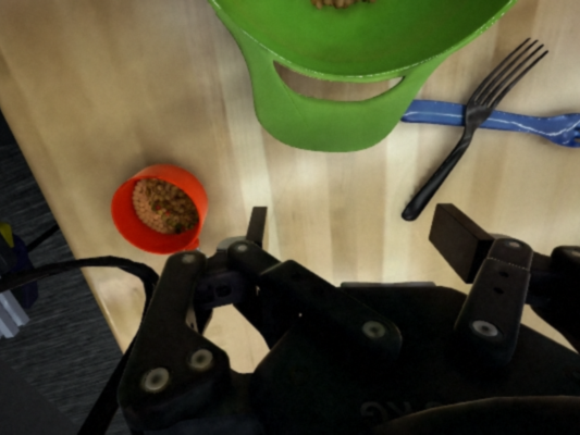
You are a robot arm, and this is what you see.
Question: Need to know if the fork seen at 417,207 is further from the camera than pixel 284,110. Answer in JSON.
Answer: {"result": true}

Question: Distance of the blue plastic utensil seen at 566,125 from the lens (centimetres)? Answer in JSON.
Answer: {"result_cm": 26.0}

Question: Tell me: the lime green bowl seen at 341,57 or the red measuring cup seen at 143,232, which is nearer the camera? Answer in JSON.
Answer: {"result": "lime green bowl"}

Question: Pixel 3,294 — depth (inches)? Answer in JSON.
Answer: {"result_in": 14.3}

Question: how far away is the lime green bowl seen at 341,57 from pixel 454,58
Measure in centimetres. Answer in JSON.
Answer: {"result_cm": 10.4}

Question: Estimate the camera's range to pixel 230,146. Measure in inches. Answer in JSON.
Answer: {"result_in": 10.3}

